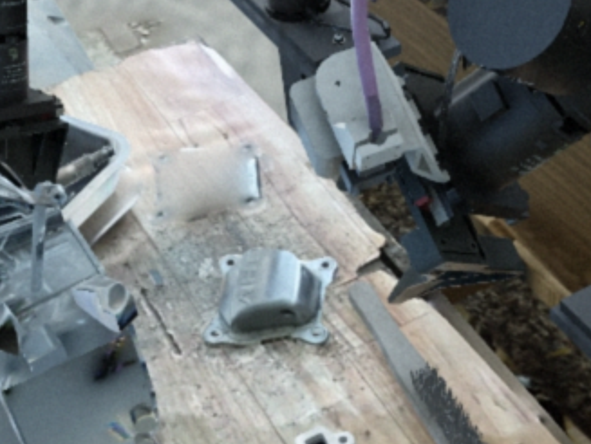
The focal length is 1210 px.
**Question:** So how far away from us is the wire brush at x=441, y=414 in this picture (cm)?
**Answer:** 86.1

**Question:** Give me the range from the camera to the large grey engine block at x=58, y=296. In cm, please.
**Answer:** 76.9

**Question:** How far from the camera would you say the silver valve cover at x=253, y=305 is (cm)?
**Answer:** 94.9

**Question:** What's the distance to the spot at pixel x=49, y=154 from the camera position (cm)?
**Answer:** 102.8

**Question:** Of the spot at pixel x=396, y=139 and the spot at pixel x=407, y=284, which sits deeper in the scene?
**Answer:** spot at pixel x=407, y=284

